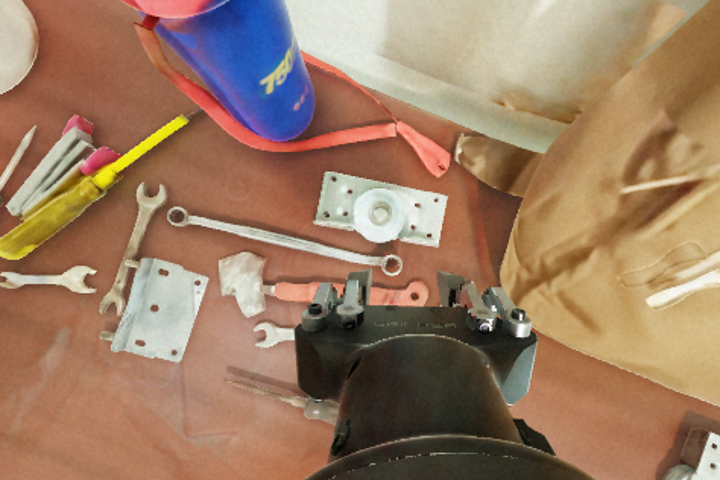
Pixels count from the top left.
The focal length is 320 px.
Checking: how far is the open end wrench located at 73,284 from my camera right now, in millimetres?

Approximately 280 mm.

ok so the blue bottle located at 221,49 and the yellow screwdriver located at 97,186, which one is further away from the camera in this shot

The yellow screwdriver.

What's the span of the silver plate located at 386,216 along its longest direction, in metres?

Approximately 0.112 m.

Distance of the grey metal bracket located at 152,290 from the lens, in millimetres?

Approximately 283 mm.

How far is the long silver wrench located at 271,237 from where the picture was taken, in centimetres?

Approximately 27.7 cm.

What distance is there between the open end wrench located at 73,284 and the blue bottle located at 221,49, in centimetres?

Approximately 25.5 cm.

